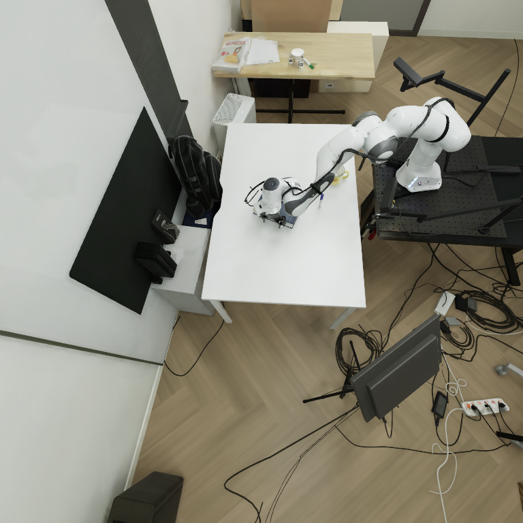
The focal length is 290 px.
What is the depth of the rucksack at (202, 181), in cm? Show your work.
Physical size ≈ 43.5 cm
Opposite edges: (191, 136), (209, 209)
Size in the image = √((209 − 191)² + (209 − 136)²) = 75 px
Depth = focal length × physical size ÷ size in the image = 290 × 43.5 ÷ 75 = 168.2 cm
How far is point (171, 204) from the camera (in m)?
1.788
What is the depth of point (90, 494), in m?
1.358
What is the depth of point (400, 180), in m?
1.476
